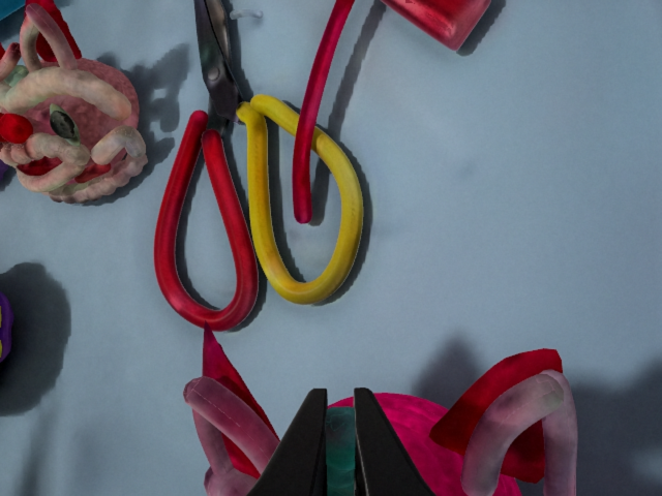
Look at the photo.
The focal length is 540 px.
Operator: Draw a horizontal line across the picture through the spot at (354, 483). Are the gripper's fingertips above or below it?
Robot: above
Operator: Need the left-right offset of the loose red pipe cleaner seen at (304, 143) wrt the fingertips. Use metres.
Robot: left by 0.013
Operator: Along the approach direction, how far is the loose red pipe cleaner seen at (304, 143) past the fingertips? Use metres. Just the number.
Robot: 0.118
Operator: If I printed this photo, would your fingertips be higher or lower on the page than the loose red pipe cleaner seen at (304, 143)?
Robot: lower
